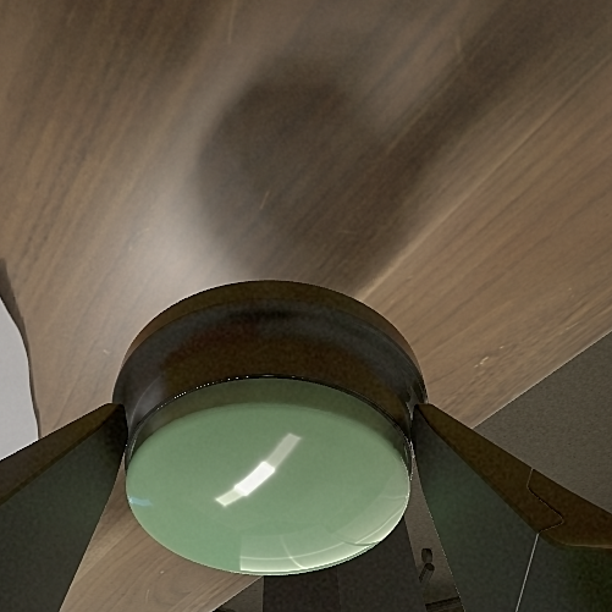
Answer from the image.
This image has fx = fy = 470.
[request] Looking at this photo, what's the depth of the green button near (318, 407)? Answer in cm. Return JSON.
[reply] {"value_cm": 9.4}
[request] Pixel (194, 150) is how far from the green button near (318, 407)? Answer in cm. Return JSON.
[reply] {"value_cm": 12.2}
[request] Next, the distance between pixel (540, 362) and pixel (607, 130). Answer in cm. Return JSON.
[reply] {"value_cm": 11.1}
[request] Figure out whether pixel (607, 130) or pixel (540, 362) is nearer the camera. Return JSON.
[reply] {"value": "pixel (607, 130)"}
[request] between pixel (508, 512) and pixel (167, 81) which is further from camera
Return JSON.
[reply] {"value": "pixel (167, 81)"}
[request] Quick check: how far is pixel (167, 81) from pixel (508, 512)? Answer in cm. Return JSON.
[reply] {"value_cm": 16.3}
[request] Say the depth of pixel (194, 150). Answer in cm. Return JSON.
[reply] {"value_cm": 17.6}
